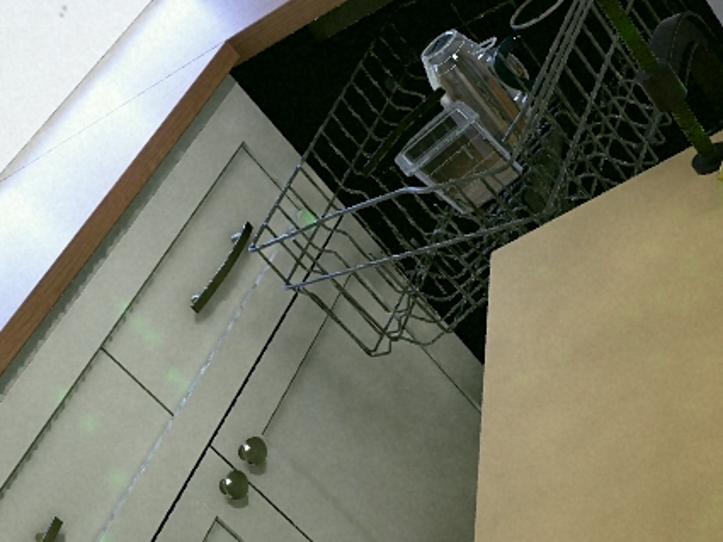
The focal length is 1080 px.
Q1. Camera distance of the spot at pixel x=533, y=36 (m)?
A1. 1.171 m

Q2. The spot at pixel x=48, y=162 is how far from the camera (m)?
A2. 1.586 m

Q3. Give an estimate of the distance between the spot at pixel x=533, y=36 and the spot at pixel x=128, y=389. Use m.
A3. 0.575 m

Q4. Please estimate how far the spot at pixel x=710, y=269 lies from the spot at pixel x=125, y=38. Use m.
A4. 1.581 m

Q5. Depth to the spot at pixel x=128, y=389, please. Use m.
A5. 1.169 m

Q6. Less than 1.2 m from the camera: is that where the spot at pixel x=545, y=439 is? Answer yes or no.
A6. Yes

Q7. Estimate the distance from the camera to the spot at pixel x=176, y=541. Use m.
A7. 1.158 m

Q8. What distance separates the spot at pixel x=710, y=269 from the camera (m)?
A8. 0.650 m

